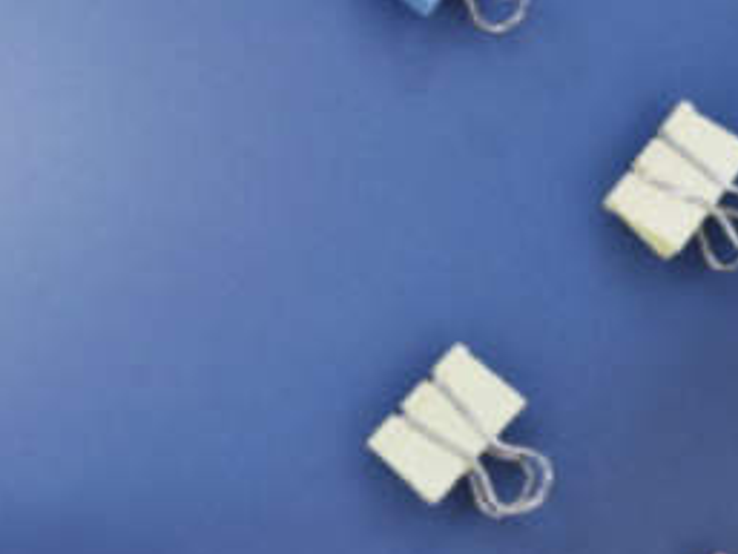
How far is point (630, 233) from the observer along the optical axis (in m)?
0.175

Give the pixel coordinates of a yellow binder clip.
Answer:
(437, 443)

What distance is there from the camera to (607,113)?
17.3 cm

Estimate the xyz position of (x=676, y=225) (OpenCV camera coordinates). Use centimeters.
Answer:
(3.4, -0.6, 16.9)

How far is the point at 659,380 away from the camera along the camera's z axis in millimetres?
177

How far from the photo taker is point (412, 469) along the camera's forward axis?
0.532ft

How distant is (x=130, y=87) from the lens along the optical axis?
15.7 centimetres

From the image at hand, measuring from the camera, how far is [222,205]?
6.32 inches

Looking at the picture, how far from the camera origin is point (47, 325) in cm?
15.5

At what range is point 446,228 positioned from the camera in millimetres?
168

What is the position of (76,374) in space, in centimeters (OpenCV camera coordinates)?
(-2.9, 1.0, 15.7)
